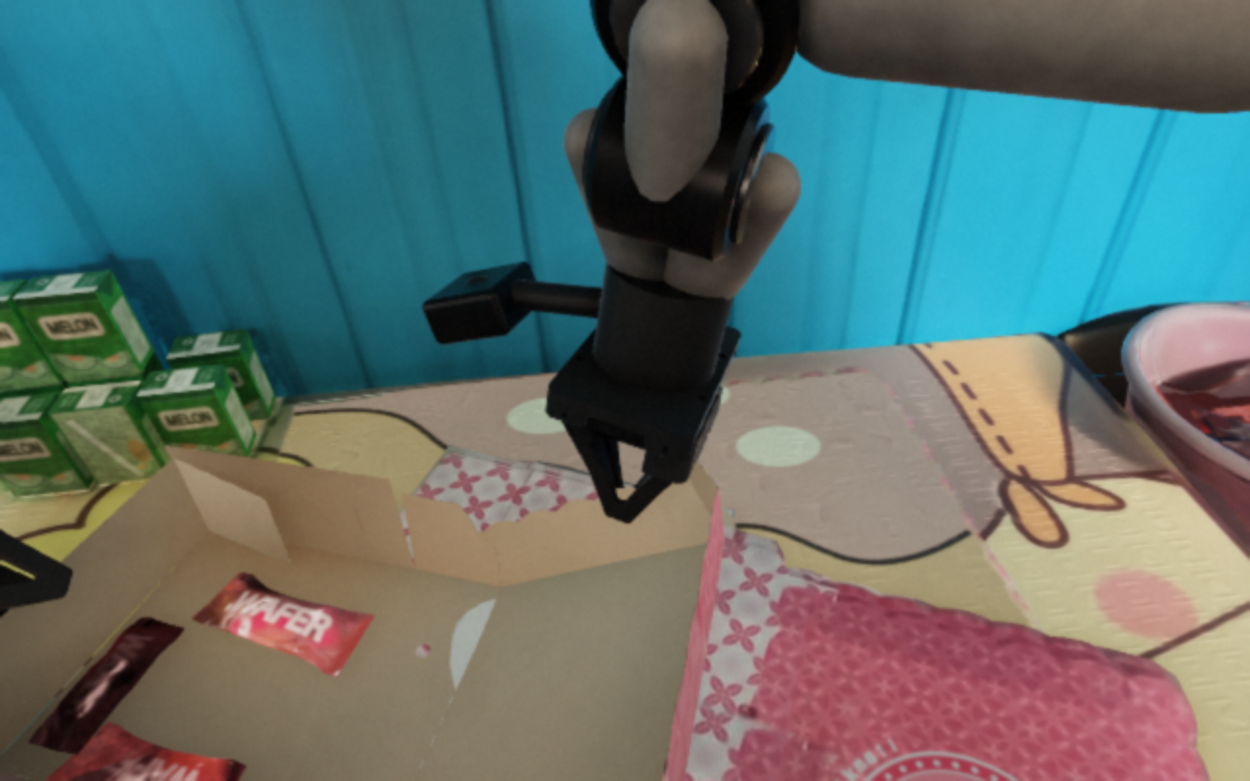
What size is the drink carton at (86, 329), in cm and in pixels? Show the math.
True span ~ 7.4 cm
Endpoints: (57, 275), (111, 376)
Apparent span = sqrt((111 - 57)**2 + (376 - 275)**2) = 115 px
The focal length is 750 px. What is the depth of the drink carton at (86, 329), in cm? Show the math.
Depth = focal length * true span / apparent span = 750 * 7.4 / 115 = 48.3 cm
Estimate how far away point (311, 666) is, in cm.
41.6
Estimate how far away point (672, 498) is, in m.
0.377
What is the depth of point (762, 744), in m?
0.378
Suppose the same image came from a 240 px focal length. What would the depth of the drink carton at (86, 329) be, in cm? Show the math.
Depth = focal length * true span / apparent span = 240 * 7.4 / 115 = 15.4 cm
